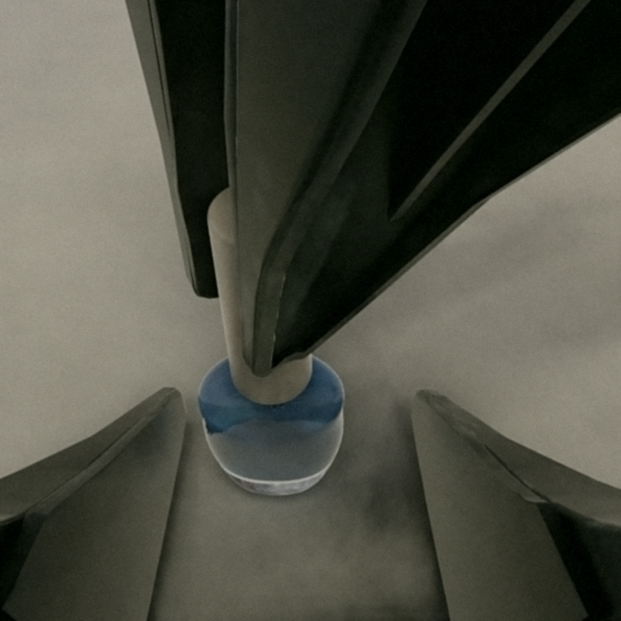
Should the end effector go left or right so it's aligned with the point at column 115, row 175?
left
Figure out whether the point at column 79, row 184 lies left or right of the hand.
left
how far from the point at column 108, row 107 are the gripper tips right now
Report lengths in inches. No need to be exact. Spell it out.
seven inches
Tell me whether the jaws would still fall short of the point at column 115, row 175 once pushed 2.6 inches along their axis.
yes
By how much should the gripper move forward to bring its tips level with the point at column 79, row 184 (inches)? No need to be exact. Spell it out.
four inches
